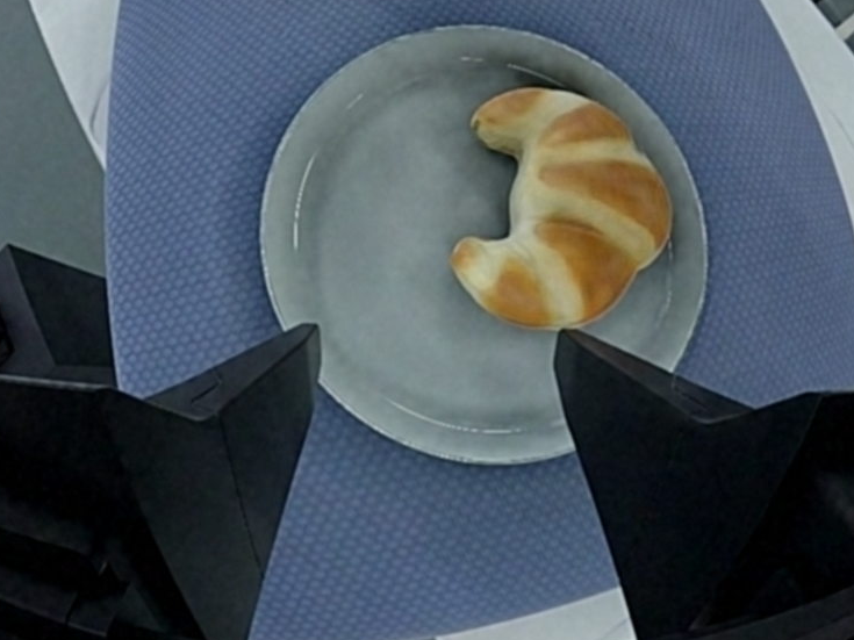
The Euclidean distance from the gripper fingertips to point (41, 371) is 41.4 cm.
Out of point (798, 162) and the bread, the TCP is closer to the bread.
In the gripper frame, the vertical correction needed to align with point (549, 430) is 6.4 cm down.
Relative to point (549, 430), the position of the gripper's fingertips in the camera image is higher.
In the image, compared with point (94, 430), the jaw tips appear higher.
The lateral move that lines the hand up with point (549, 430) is 4.8 cm to the right.
